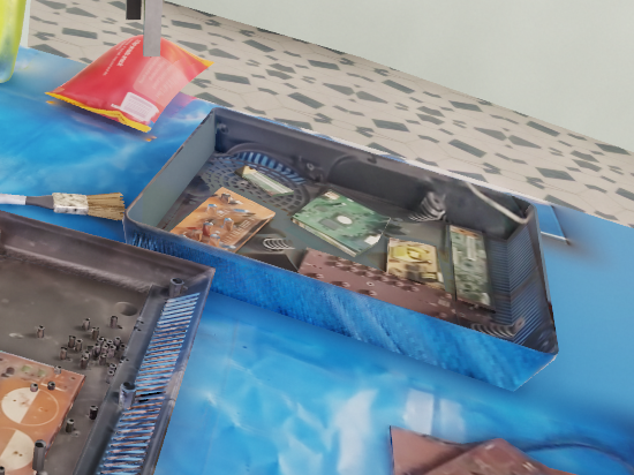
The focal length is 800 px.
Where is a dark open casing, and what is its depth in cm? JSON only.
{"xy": [277, 152], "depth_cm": 83.9}
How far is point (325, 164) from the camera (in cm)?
83.3
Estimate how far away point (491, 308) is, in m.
0.694
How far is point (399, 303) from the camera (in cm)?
66.8
